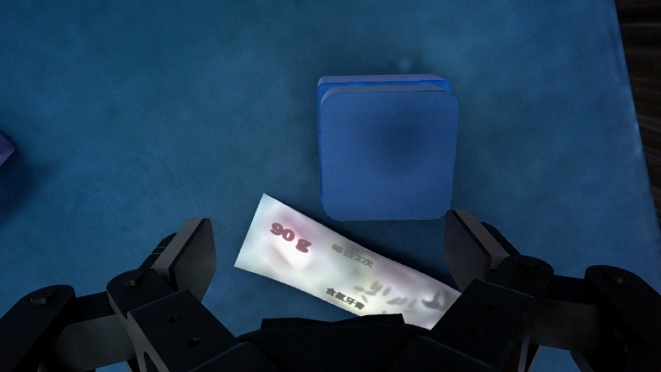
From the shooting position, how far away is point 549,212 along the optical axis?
0.25 metres

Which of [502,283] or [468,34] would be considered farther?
[468,34]

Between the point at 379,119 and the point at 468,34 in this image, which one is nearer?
the point at 379,119

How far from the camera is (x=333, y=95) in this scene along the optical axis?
0.17 meters

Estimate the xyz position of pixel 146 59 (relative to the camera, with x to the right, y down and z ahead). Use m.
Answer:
(-0.098, -0.067, 0.214)

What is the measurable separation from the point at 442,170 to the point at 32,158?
23.1 centimetres

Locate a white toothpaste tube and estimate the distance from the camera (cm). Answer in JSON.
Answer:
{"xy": [308, 262], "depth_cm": 24.6}

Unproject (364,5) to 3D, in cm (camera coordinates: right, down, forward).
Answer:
(1.7, -9.2, 20.5)

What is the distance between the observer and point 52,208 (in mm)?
245

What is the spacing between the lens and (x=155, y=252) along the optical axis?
126 millimetres

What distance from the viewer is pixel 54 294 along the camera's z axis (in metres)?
0.10

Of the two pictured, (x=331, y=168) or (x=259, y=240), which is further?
(x=259, y=240)

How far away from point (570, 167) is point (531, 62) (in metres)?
0.07

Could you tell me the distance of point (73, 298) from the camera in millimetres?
97

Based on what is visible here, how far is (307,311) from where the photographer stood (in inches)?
10.72

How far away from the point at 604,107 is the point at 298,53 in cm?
17.2

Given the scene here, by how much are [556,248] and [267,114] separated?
0.20 metres

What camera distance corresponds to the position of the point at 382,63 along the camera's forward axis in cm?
21.5

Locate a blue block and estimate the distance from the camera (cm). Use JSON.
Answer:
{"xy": [394, 176], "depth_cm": 18.2}
